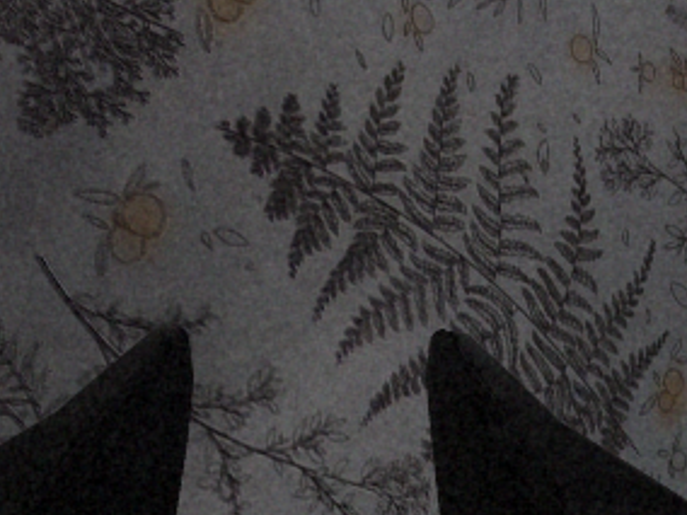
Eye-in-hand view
Query: Guess how far the point at (228, 73) is from the lens. Answer in a sentence.
Result: The scene depth at the point at (228, 73) is 23.4 centimetres.
Query: What distance separates the point at (269, 83) from the point at (139, 330)? Answer in a sentence.
Result: distance from the point at (269, 83) to the point at (139, 330) is roughly 6.6 centimetres
Query: Estimate the distance from the camera to the point at (410, 206). Answer in a sentence.
Result: In camera coordinates, the point at (410, 206) has a depth of 26.2 centimetres.
Query: what is distance of the point at (139, 330) to the camera
Answer in a sentence.
Result: The photo places the point at (139, 330) at a depth of 22.6 centimetres.
Query: Where along the depth axis is the point at (337, 76), counting from the camera? Answer in a sentence.
Result: From the viewpoint of this photo, the point at (337, 76) is 24.9 centimetres away.
Query: the depth at the point at (119, 407)? Answer in a sentence.
Result: The camera is separated from the point at (119, 407) by 11.0 centimetres.
Query: what depth is the point at (269, 83) at
Answer in a sentence.
Result: The range from the camera to the point at (269, 83) is 23.9 centimetres.
